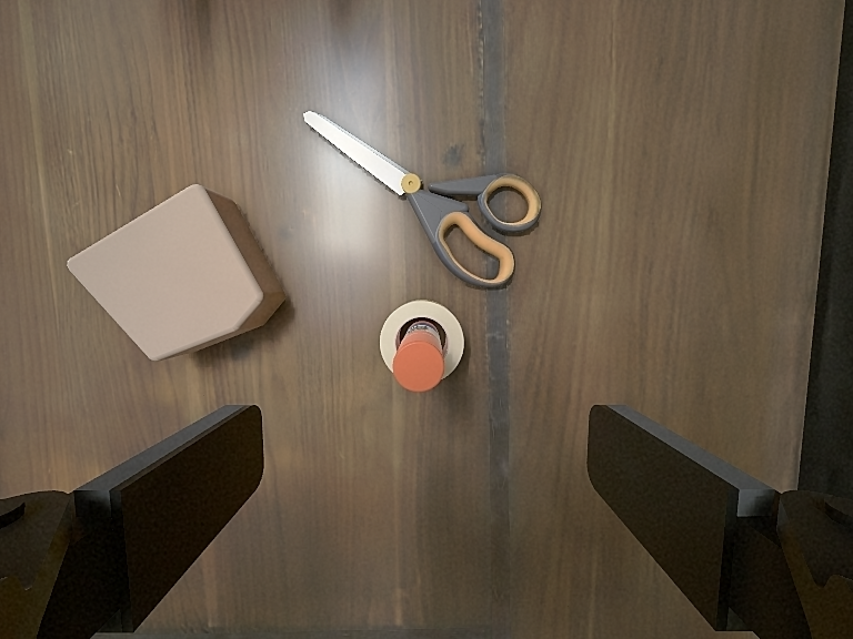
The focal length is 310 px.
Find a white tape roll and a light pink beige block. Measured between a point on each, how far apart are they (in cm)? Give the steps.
White tape roll: at (413, 310), depth ≈ 23.2 cm
Light pink beige block: at (196, 245), depth ≈ 21.7 cm
Gap across the image ≈ 15.6 cm
Depth gap = 23.2 - 21.7 = 1.5 cm
Total distance = √(gap across the image² + depth gap²) = √(15.6² + 1.5²) = 15.7 cm
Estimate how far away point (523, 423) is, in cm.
26.8
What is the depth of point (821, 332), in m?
0.33
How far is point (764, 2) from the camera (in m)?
0.24
